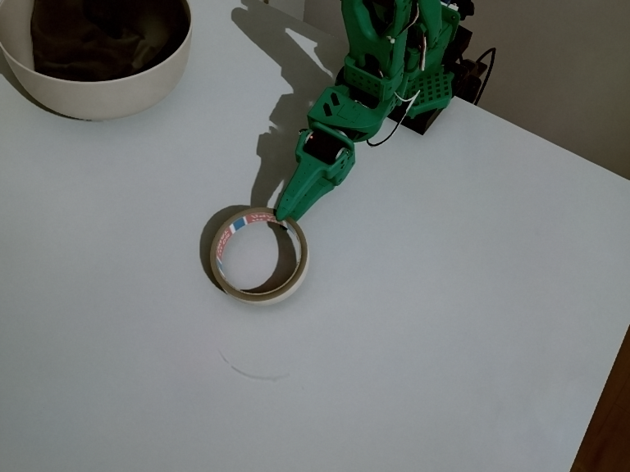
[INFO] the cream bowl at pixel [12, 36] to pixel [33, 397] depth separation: 0.172 meters
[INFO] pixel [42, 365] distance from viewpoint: 0.613 meters
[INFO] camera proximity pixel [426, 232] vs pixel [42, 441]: pixel [42, 441]
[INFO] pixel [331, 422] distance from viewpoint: 0.609 meters
